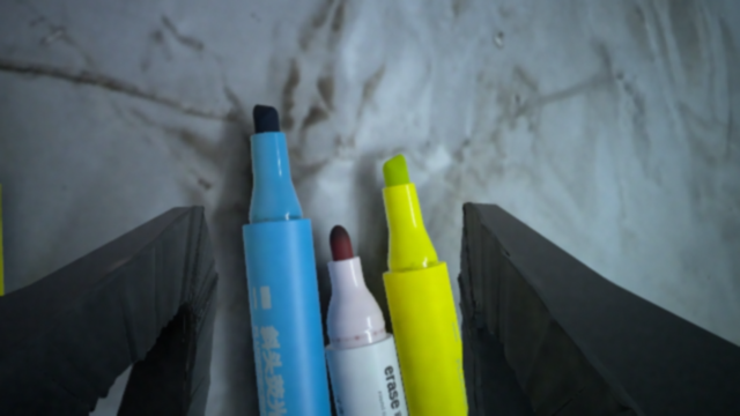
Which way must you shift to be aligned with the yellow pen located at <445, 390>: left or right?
right
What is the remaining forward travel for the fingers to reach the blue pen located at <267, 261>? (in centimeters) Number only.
3.8
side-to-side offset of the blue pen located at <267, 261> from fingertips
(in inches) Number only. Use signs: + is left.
+0.7
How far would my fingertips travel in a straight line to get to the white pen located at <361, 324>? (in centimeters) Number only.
5.9
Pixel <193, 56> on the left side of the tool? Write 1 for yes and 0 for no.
1
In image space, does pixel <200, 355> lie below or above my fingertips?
below
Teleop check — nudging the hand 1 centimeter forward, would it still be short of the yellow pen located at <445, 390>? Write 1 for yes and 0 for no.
1
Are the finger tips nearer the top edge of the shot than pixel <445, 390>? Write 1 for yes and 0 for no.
1
